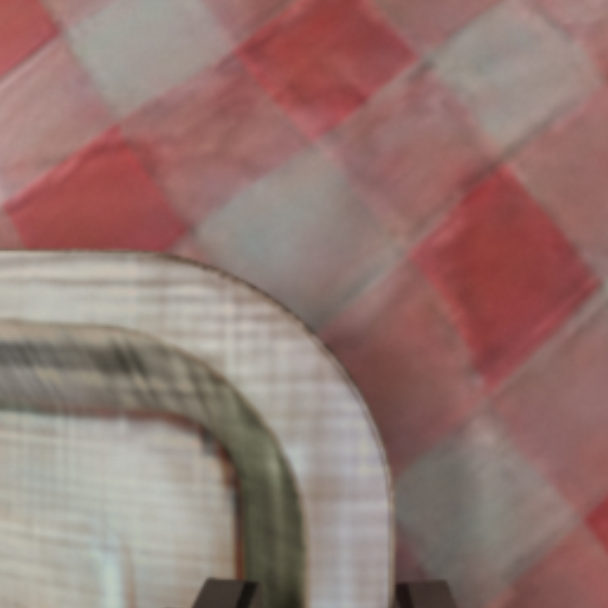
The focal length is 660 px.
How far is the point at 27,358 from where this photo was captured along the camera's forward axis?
0.093 m

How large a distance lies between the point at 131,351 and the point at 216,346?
0.014 meters

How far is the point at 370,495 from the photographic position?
0.257 feet

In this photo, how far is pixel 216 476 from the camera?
3.84 inches

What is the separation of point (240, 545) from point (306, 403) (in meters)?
0.030

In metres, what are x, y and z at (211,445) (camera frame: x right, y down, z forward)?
(-0.014, 0.021, 0.098)

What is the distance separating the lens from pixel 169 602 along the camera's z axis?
9.6 cm

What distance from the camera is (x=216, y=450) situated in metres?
0.098

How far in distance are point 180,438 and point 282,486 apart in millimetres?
23

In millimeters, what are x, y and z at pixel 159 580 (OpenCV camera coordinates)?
(-23, 43, 96)

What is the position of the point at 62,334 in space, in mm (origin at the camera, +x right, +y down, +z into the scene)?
(-33, 5, 88)

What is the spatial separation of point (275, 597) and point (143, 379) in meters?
0.036

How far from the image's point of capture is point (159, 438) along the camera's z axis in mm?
99

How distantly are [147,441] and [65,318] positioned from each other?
0.025m

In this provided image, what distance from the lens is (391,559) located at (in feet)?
0.253

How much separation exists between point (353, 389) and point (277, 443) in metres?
0.011

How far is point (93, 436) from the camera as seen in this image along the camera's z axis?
0.330 ft

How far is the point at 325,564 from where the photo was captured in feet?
0.255
